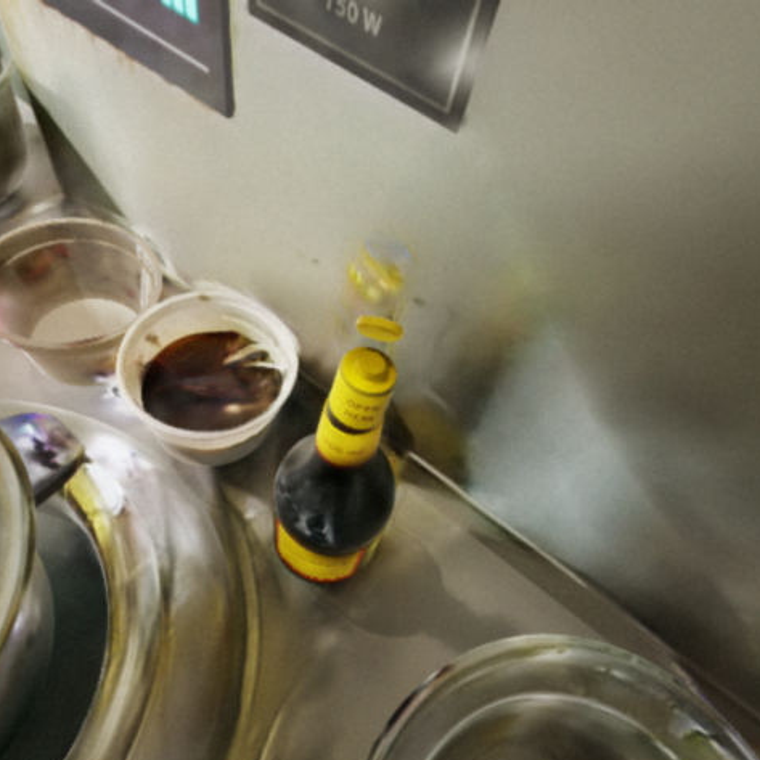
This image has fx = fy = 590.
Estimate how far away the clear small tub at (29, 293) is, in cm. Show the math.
Physical span ≈ 14.8 cm
Opposite edges: (25, 358), (97, 220)
Apparent span = sqrt((97 - 25)^2 + (358 - 220)^2) = 156 px
Depth = focal length * physical span / apparent span = 590 * 14.8 / 156 = 56.0 cm
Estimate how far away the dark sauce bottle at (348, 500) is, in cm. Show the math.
Physical span ≈ 8.5 cm
Opposite edges: (276, 473), (390, 516)
Apparent span = sqrt((390 - 276)^2 + (516 - 473)^2) = 122 px
Depth = focal length * physical span / apparent span = 590 * 8.5 / 122 = 41.1 cm
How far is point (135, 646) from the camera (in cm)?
38.5
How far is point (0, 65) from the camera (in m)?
0.592
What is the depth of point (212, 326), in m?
0.555
